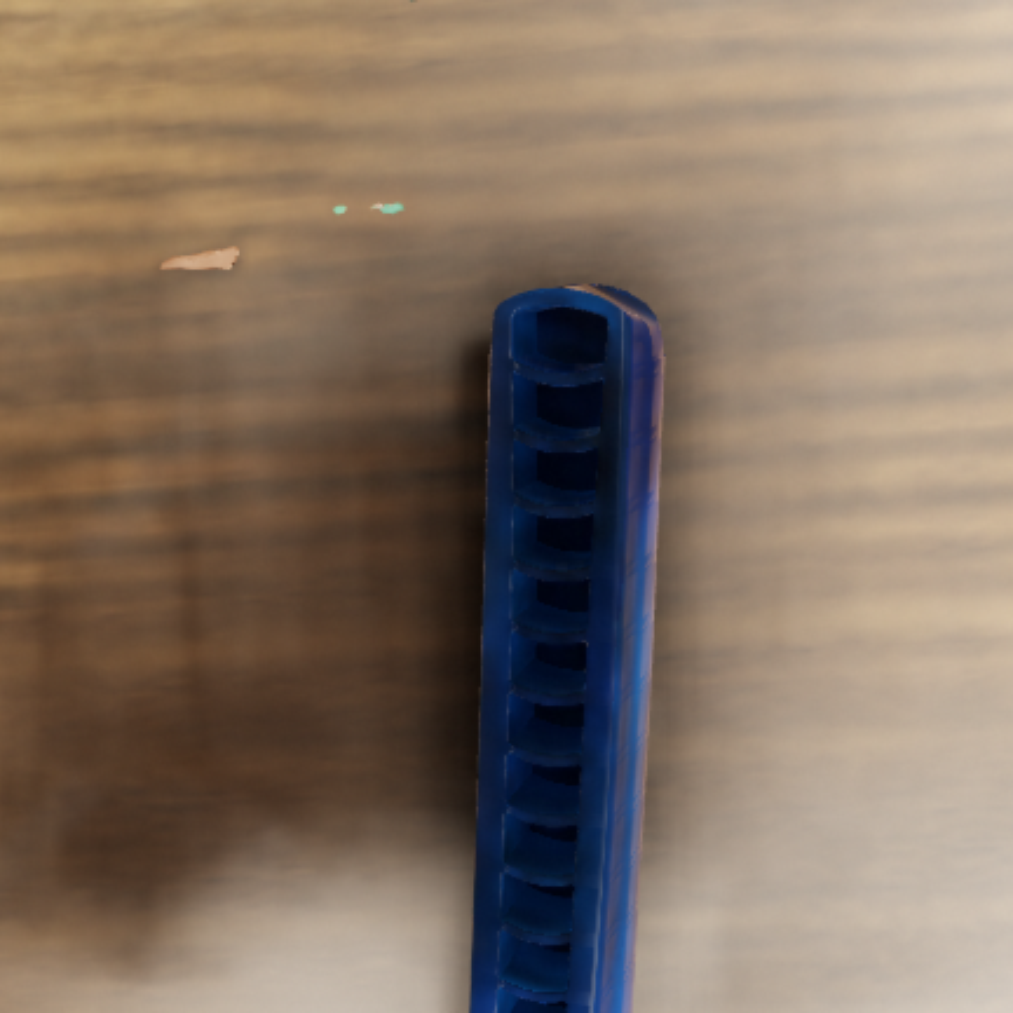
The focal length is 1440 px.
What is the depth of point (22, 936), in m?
0.116
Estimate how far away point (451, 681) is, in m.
0.109
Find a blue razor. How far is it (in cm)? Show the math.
Location: (545, 932)
Edge pixels: (480, 646), (651, 653)
Apparent span = √((651 − 480)² + (653 − 646)²) = 171 px
Physical span ≈ 1.2 cm
Depth = focal length × physical span / apparent span = 1440 × 1.2 / 171 = 10.1 cm
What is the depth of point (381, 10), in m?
0.101
